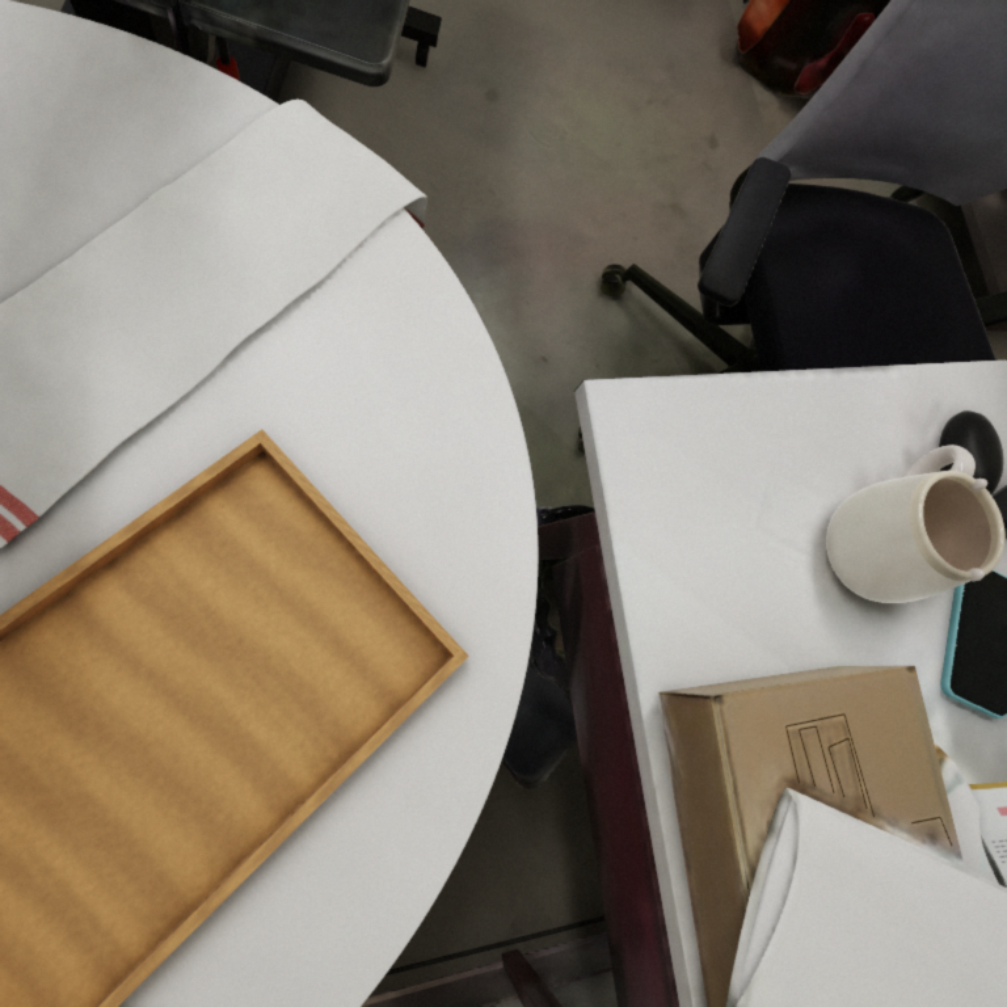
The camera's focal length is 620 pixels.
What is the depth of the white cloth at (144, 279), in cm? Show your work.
Physical span ≈ 14.2 cm
Endpoints: (106, 229), (212, 370)
Span in the image = √((212 − 106)² + (370 − 229)²) = 176 px
Distance = focal length × physical span / span in the image = 620 × 14.2 / 176 = 50.0 cm
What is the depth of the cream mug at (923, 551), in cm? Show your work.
Physical span ≈ 10.2 cm
Endpoints: (885, 481), (945, 591)
Span in the image = √((945 − 885)² + (591 − 481)²) = 125 px
Distance = focal length × physical span / span in the image = 620 × 10.2 / 125 = 50.6 cm
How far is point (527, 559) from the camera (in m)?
0.517
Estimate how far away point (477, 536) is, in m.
0.512
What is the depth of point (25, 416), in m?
0.442
